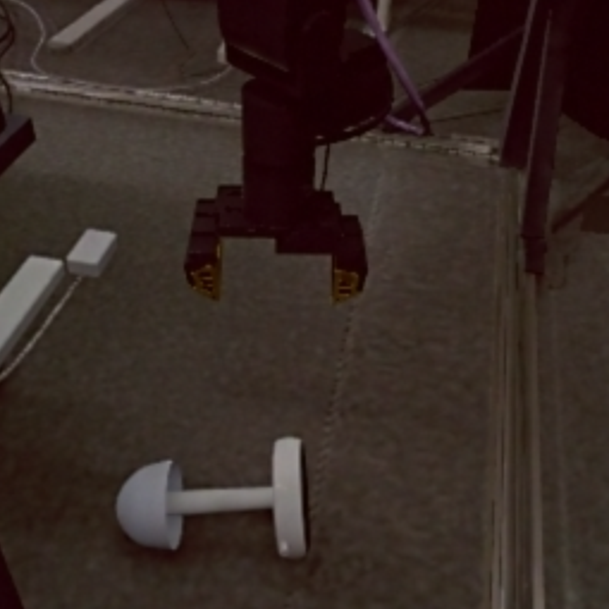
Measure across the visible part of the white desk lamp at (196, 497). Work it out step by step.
True span ≈ 20.2 cm
Endpoints: (117, 497), (307, 497)
Apparent span = 307 - 117 = 190 px
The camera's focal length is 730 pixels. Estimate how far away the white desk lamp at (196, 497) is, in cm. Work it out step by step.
Distance from the camera = focal length × true span / apparent span = 730 × 20.2 / 190 = 77.6 cm
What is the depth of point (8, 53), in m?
1.782
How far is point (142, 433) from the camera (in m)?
0.908
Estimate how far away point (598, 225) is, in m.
1.302
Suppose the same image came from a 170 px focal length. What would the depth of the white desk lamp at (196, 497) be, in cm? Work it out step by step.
Distance from the camera = focal length × true span / apparent span = 170 × 20.2 / 190 = 18.1 cm
